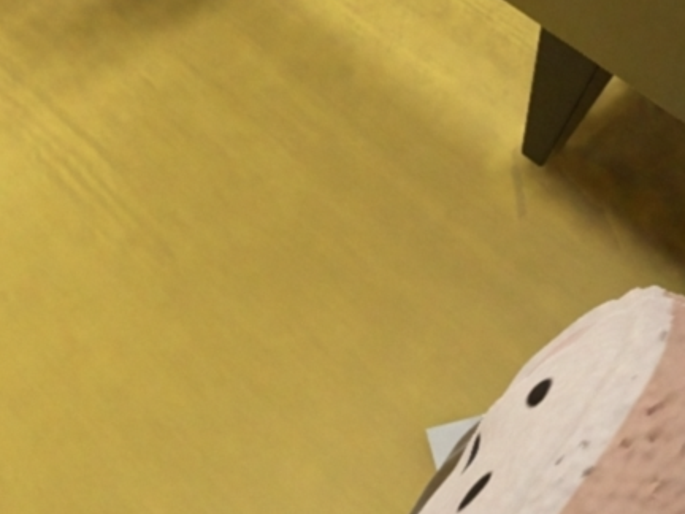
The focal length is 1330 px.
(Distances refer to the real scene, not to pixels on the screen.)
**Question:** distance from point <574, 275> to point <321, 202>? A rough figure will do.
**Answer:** 5 inches.

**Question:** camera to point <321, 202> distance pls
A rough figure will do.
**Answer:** 25 inches.

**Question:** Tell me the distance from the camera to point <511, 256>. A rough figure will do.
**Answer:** 24 inches.

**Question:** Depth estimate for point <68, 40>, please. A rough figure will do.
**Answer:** 29 inches.

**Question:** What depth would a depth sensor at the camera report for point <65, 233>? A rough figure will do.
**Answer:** 25 inches.

